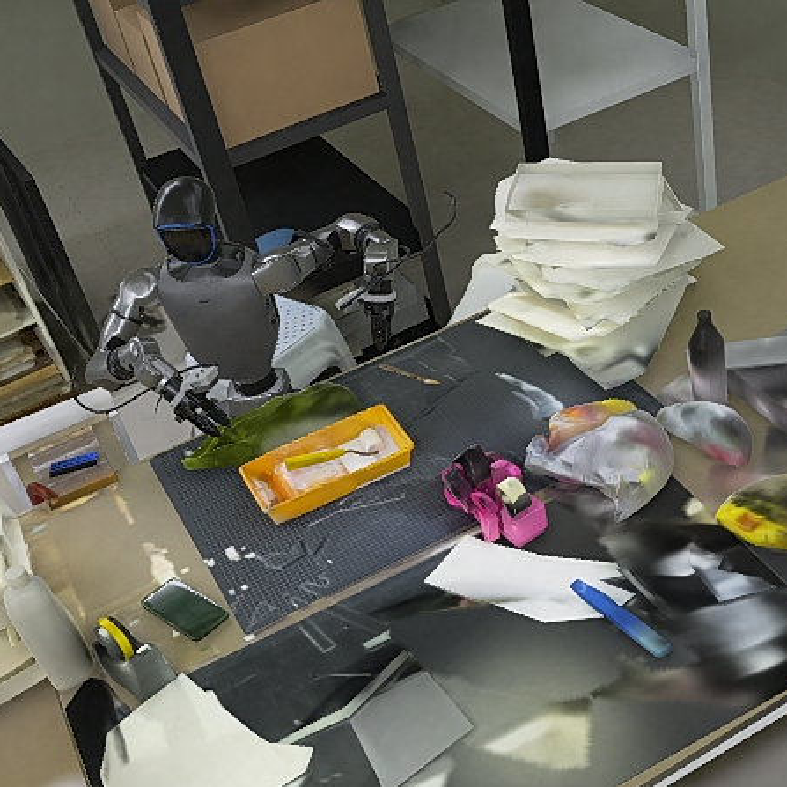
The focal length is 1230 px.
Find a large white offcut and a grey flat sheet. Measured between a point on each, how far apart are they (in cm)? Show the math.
Large white offcut: pixel (161, 782), depth ≈ 184.4 cm
Grey flat sheet: pixel (404, 745), depth ≈ 182.7 cm
Difference in the image plane ≈ 37.2 cm
Depth difference = 184.4 - 182.7 = 1.7 cm
Distance = √(difference in the image plane² + depth difference²) = √(37.2² + 1.7²) = 37.2 cm
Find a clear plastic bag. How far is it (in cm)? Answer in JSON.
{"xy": [634, 437], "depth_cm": 220.1}
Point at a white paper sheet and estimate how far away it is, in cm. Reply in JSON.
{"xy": [472, 560], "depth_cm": 211.0}
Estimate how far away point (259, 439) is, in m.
2.434
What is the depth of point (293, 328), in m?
3.073
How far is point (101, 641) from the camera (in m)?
2.012
